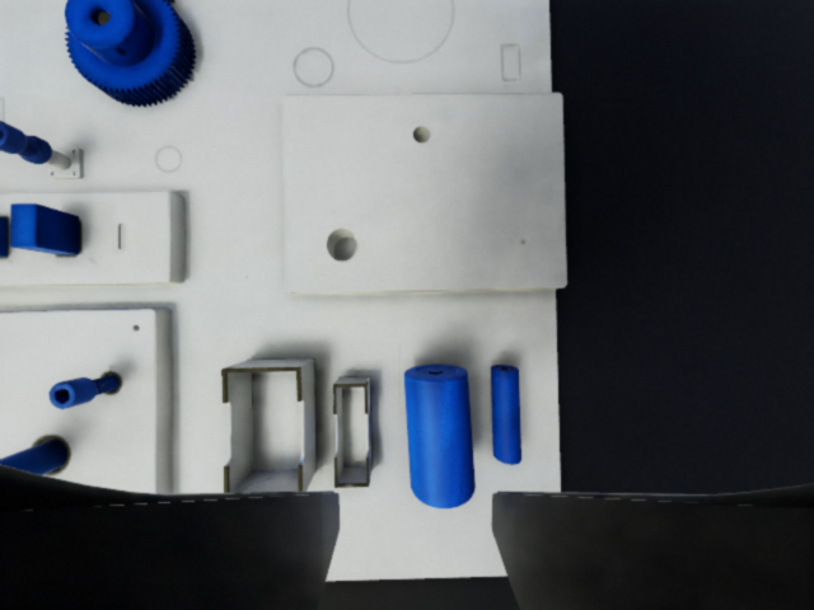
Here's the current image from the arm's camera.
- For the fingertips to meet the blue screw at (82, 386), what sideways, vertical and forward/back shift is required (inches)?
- Left 6.1 inches; up 0.7 inches; forward 1.8 inches.
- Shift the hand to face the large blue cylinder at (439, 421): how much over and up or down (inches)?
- Right 0.5 inches; up 0.2 inches.
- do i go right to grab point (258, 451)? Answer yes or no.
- No.
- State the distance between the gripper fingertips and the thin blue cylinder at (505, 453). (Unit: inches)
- 3.0 inches.
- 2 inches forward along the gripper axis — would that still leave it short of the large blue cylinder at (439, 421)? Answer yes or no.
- No.
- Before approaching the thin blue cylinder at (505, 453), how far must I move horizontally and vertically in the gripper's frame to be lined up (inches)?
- Right 1.9 inches; down 0.9 inches.
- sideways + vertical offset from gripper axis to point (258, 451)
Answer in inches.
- Left 3.5 inches; down 1.2 inches.
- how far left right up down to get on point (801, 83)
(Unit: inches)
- Right 9.7 inches; up 7.6 inches.
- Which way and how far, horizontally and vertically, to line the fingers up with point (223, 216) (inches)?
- Left 4.3 inches; up 4.1 inches.
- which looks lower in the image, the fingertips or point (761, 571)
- Point (761, 571).
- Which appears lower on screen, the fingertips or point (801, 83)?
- The fingertips.
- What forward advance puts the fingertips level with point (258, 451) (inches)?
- 2.6 inches.
